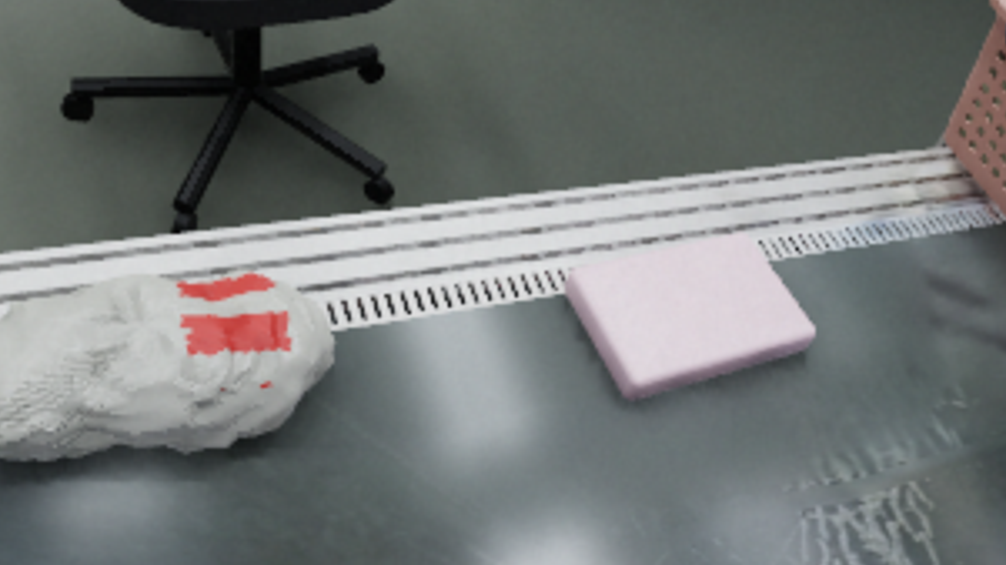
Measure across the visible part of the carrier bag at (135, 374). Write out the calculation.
Real size ≈ 11.3 cm
Edges: (131, 274), (139, 447)
Size in the image = √((139 - 131)² + (447 - 274)²) = 173 px
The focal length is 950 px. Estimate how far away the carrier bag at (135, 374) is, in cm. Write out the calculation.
Depth = focal length × real size / size in the image = 950 × 11.3 / 173 = 62.1 cm
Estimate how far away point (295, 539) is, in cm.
62.9
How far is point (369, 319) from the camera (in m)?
0.760
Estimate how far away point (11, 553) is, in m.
0.583
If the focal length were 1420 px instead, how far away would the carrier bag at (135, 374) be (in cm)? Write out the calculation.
Depth = focal length × real size / size in the image = 1420 × 11.3 / 173 = 92.8 cm
